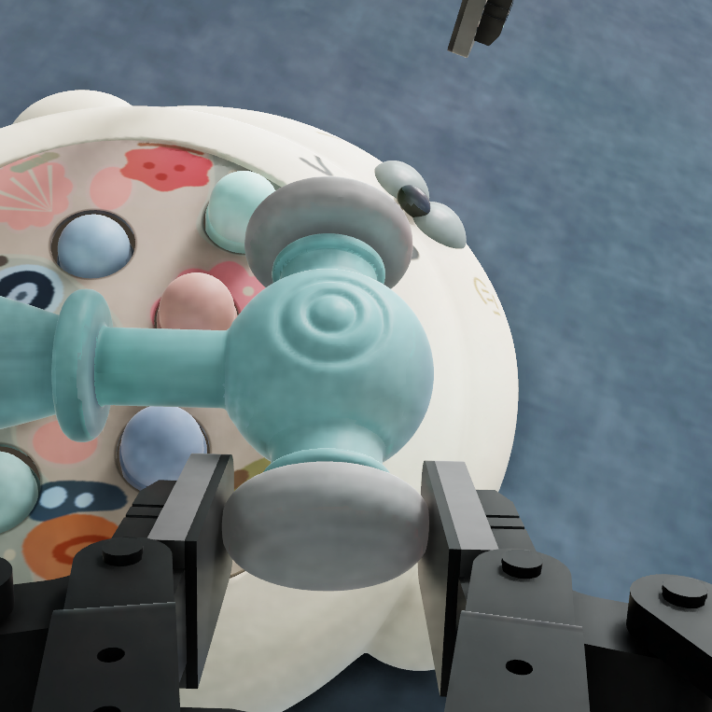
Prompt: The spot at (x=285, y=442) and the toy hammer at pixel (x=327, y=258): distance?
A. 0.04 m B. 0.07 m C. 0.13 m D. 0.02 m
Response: A. 0.04 m

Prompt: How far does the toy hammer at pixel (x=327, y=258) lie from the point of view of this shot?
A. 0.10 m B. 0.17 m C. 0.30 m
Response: B. 0.17 m

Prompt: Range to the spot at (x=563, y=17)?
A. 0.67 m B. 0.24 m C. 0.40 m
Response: C. 0.40 m

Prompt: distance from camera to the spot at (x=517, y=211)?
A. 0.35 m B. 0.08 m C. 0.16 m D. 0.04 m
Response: A. 0.35 m

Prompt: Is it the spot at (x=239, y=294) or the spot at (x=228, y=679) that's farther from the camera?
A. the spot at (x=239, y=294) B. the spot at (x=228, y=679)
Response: A. the spot at (x=239, y=294)

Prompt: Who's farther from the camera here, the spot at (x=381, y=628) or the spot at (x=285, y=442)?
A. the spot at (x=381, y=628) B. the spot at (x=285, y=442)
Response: A. the spot at (x=381, y=628)

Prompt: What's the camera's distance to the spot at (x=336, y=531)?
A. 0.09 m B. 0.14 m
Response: B. 0.14 m

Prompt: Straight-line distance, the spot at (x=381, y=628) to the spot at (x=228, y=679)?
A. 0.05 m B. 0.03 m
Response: A. 0.05 m

